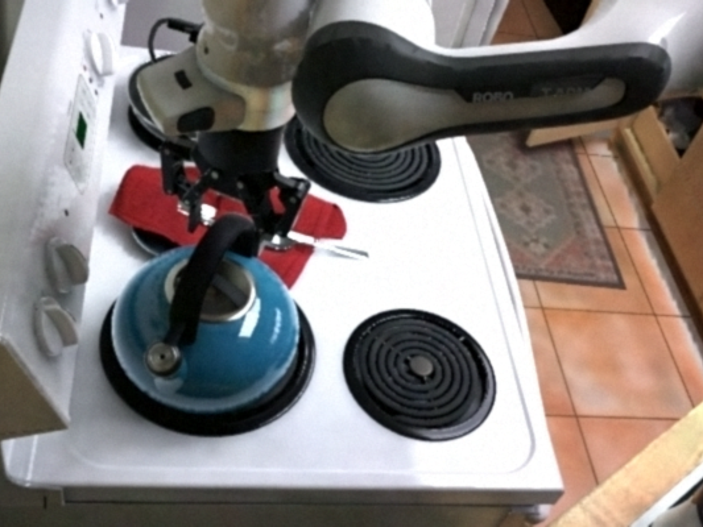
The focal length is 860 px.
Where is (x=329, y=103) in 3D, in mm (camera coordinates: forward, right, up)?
(575, -15, 107)

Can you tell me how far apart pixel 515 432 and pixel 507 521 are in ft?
0.343

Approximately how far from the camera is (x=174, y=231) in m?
1.083

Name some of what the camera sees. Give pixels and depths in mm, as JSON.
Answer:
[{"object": "blue kettle", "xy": [195, 356], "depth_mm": 866}, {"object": "stove knob", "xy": [106, 66], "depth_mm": 1019}]

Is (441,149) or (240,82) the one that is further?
(441,149)

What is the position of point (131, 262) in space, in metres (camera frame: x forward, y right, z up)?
(1.065, -0.273, 0.001)

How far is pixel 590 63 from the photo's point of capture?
0.576 m

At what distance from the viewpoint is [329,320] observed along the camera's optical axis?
1070 millimetres

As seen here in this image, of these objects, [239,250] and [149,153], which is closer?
[239,250]

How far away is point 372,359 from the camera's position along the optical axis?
103.1 centimetres

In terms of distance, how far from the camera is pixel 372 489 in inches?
36.34

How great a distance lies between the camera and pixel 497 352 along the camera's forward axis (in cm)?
109.3

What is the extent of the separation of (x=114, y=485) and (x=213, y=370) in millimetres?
151

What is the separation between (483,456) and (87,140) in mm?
571

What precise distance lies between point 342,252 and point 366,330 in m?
0.127

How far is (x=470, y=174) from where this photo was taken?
1315mm

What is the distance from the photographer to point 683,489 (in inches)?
46.13

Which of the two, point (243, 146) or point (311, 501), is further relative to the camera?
point (311, 501)
